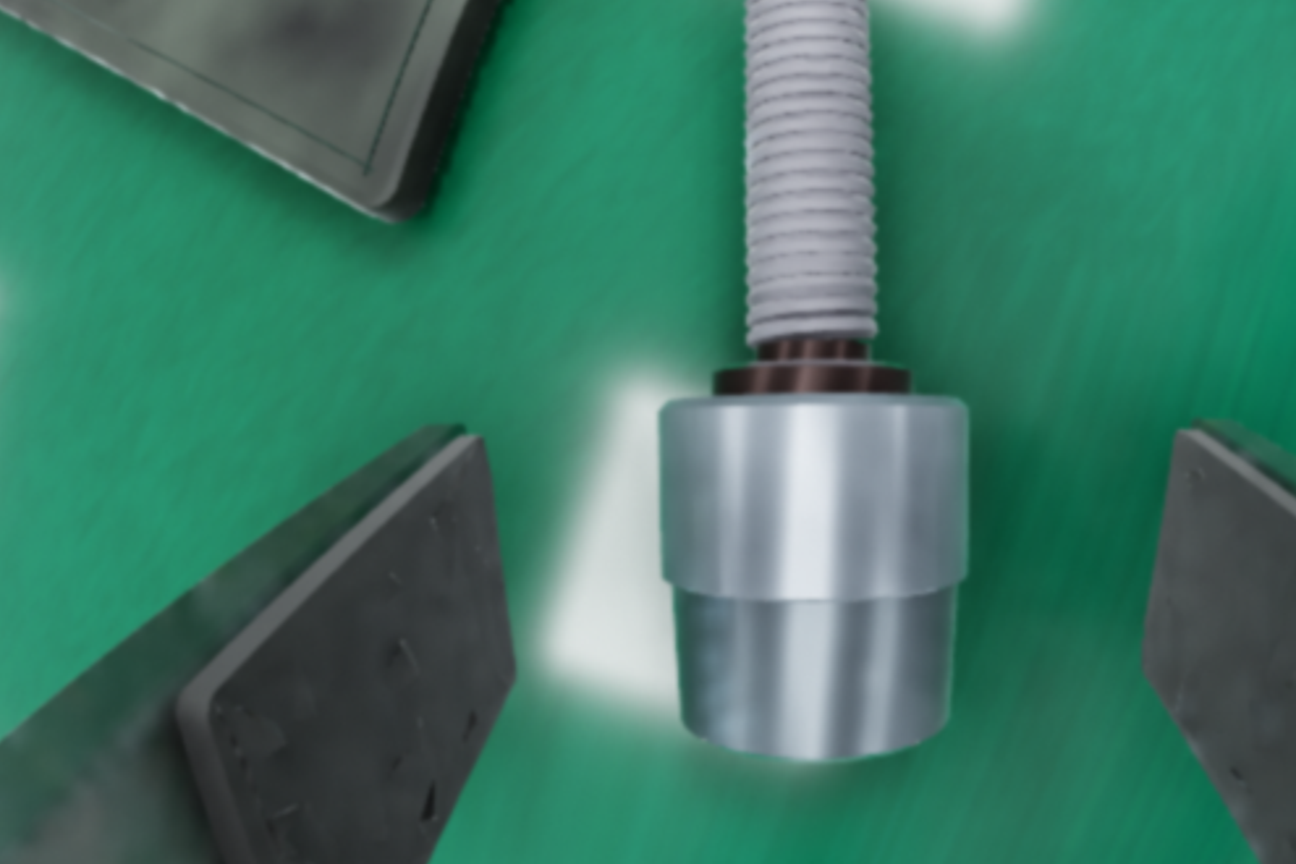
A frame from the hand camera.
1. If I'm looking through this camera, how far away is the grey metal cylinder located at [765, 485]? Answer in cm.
8.0 centimetres.
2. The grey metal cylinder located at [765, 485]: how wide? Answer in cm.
3.0 centimetres.
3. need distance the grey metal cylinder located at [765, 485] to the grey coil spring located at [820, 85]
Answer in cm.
4.1 centimetres.
